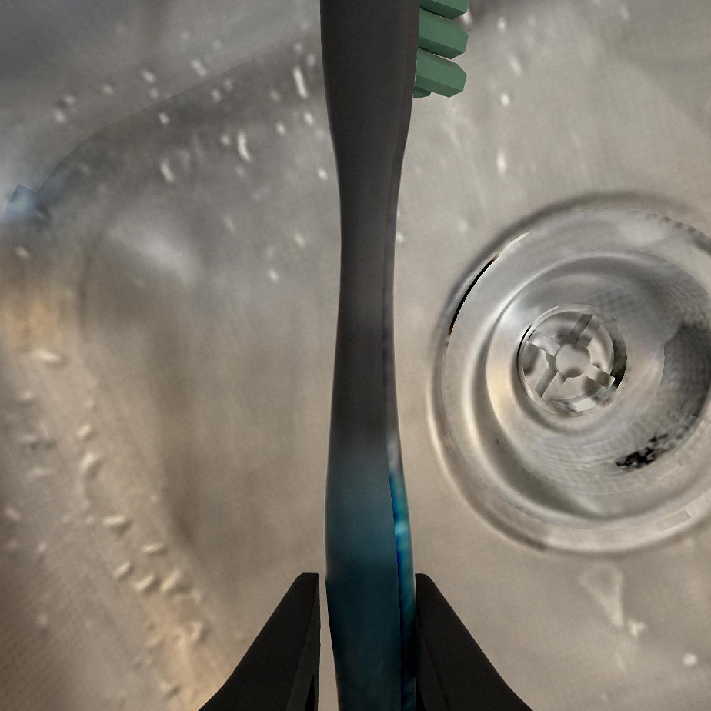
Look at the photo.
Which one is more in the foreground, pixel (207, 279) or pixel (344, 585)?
pixel (344, 585)

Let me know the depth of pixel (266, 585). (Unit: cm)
23.5

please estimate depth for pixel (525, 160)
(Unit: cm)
21.9

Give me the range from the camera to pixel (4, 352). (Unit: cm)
20.6

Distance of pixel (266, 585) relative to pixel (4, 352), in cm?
11.8

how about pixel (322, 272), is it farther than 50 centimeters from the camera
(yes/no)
No

